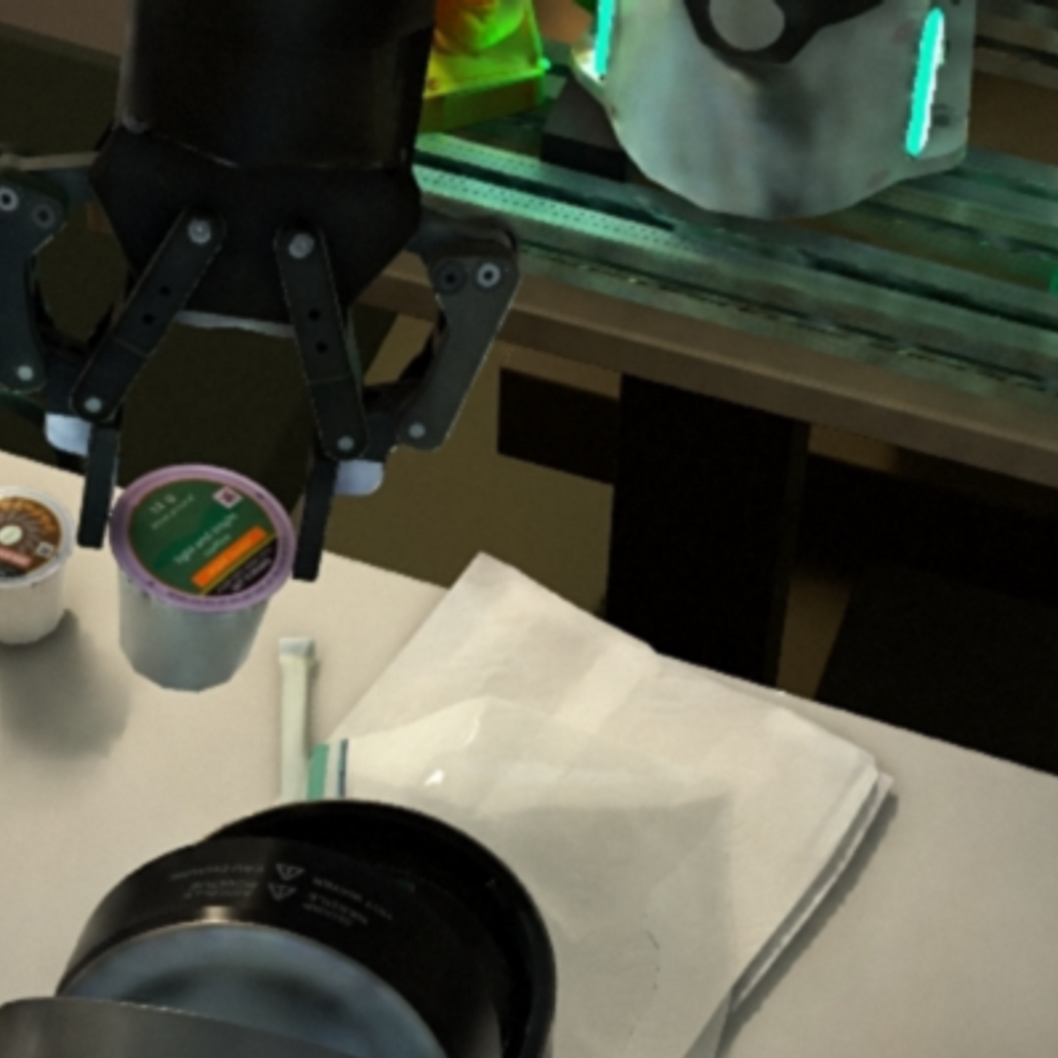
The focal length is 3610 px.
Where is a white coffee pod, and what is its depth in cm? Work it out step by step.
Pixel: (19, 535)
Endpoints: (10, 487), (10, 642)
Size in pixels = 642 - 487 = 155 px
Physical size ≈ 6.0 cm
Distance = focal length · physical size / size in pixels = 3610 · 6.0 / 155 = 139.7 cm
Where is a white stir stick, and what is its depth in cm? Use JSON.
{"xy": [293, 766], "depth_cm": 136.1}
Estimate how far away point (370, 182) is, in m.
0.90
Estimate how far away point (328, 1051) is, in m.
0.79
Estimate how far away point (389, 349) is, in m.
2.67
